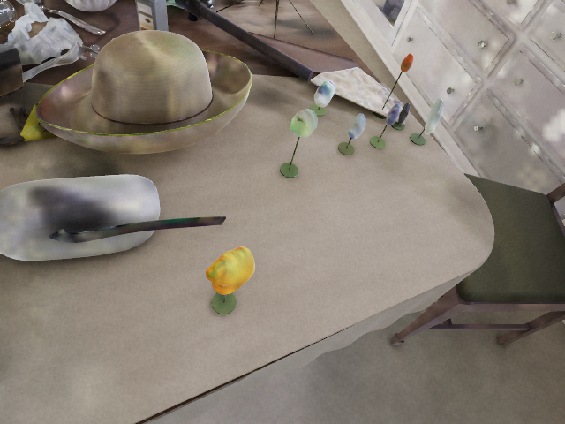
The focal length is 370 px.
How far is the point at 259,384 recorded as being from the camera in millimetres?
542

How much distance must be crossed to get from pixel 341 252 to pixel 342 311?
92mm

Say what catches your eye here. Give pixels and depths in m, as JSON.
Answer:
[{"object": "yellow-orange flower", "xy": [228, 275], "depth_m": 0.370}, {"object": "wide-brimmed hat", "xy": [119, 90], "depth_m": 0.513}, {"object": "metal spoon", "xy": [39, 2], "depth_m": 0.755}]

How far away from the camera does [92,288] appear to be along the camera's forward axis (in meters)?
0.459

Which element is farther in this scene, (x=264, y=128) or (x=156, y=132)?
(x=264, y=128)

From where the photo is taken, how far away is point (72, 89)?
0.634 meters

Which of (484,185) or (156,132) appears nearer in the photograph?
(156,132)

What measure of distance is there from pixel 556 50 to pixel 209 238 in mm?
1546

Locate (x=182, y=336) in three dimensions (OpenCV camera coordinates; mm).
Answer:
(-121, 149, 446)

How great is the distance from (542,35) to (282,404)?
1628 millimetres

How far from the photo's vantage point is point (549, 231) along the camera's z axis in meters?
1.126

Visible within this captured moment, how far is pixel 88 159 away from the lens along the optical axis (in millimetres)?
566

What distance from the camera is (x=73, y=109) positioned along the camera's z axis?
0.595m

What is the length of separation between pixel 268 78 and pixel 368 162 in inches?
10.86

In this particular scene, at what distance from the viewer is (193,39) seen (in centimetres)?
79.2

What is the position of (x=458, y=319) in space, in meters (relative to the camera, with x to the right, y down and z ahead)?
(0.668, 0.407, 1.407)

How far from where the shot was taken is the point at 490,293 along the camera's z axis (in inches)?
37.75
